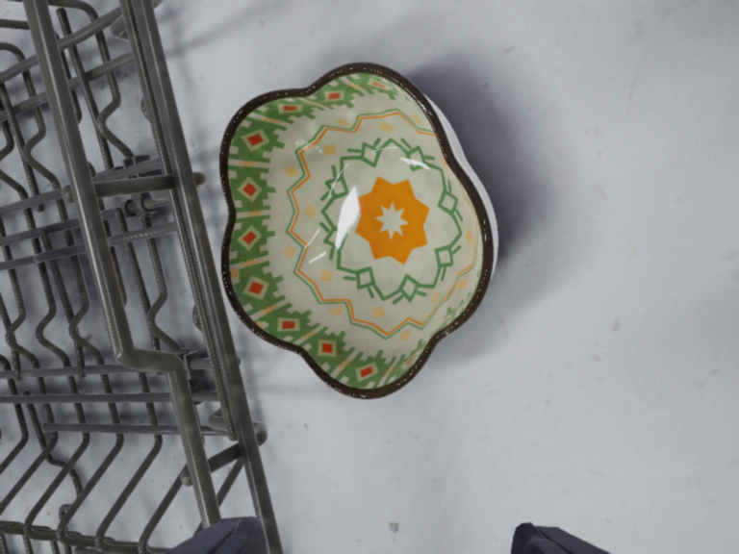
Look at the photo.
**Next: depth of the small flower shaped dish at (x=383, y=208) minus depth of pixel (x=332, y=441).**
about -4.1 cm

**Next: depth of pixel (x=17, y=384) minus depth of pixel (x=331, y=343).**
about 16.6 cm

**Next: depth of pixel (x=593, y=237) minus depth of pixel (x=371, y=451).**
about -6.3 cm

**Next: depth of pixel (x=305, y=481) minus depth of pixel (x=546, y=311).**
about 7.2 cm

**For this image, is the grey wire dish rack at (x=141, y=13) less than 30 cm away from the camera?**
yes

